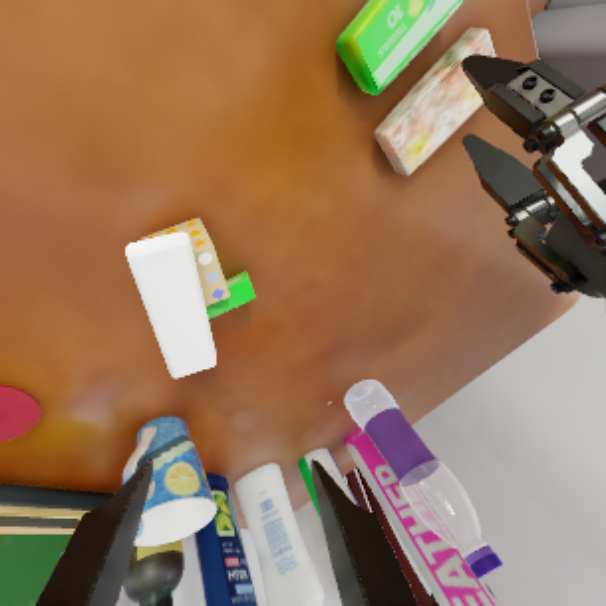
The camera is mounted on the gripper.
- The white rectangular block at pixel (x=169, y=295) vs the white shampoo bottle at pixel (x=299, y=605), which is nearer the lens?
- Of the white shampoo bottle at pixel (x=299, y=605) and the white rectangular block at pixel (x=169, y=295), the one nearer the lens is the white rectangular block.
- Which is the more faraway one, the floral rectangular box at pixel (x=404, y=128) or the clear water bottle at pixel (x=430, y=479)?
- Seen from the camera, of the floral rectangular box at pixel (x=404, y=128) and the clear water bottle at pixel (x=430, y=479) the further one is the clear water bottle.
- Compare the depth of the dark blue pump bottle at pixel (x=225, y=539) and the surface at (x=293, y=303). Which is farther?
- When the dark blue pump bottle at pixel (x=225, y=539) and the surface at (x=293, y=303) are compared by camera distance, the farther is the dark blue pump bottle at pixel (x=225, y=539).
